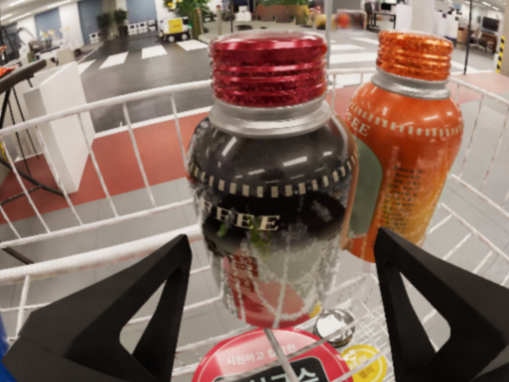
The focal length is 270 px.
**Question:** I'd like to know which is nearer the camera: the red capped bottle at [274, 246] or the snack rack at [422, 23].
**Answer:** the red capped bottle

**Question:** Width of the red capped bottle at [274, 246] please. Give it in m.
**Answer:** approx. 0.054 m

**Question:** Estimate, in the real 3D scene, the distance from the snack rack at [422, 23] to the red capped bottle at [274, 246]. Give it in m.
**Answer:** approx. 0.205 m

